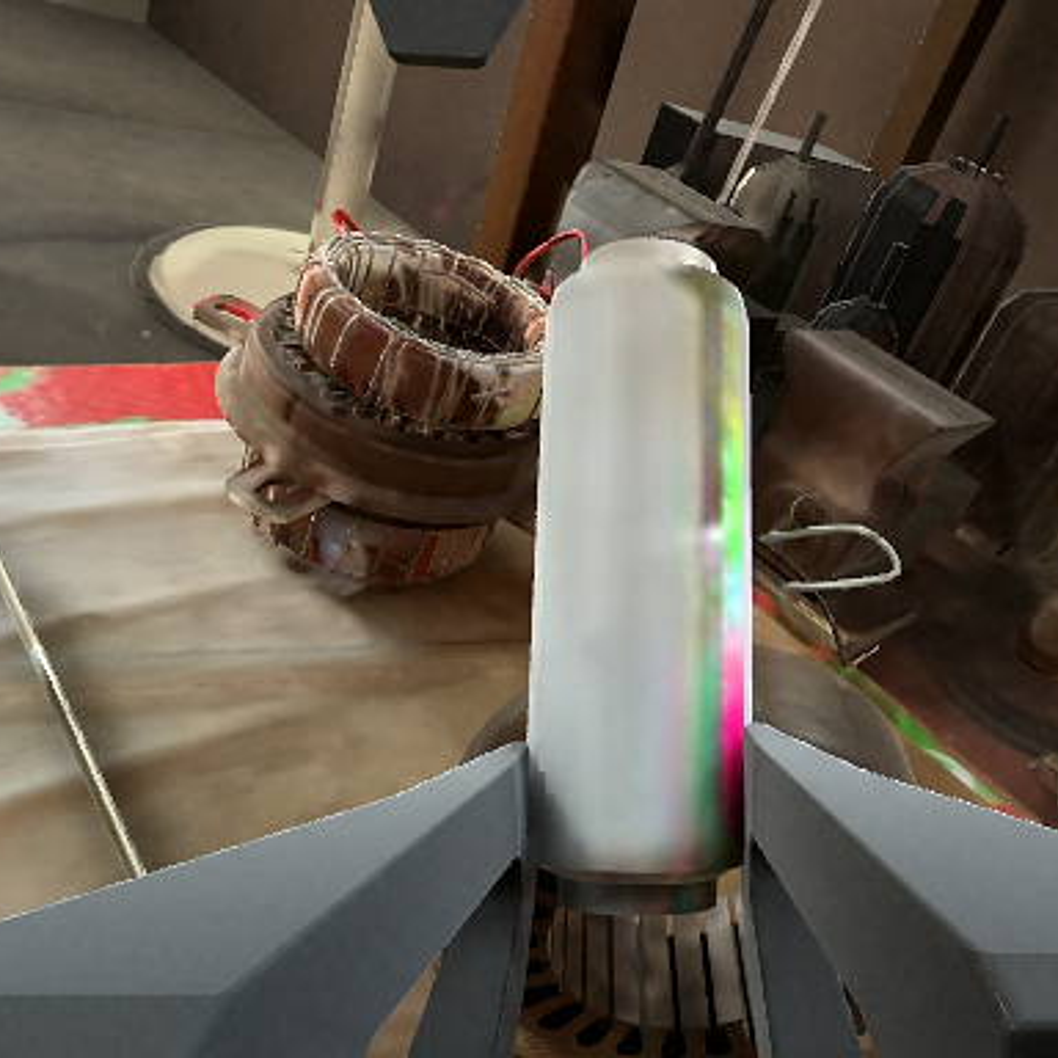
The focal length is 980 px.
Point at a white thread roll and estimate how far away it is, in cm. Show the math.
Position in the image: (615, 428)
Edges: (631, 914), (660, 239)
Span in the image = sqrt((660 - 631)**2 + (914 - 239)**2) = 676 px
Actual span ~ 7.4 cm
Depth = focal length * actual span / span in the image = 980 * 7.4 / 676 = 10.7 cm
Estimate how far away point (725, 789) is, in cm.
10.3
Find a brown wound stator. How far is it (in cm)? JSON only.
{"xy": [398, 389], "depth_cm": 27.2}
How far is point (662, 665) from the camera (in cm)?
10.2
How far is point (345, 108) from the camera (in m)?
1.092
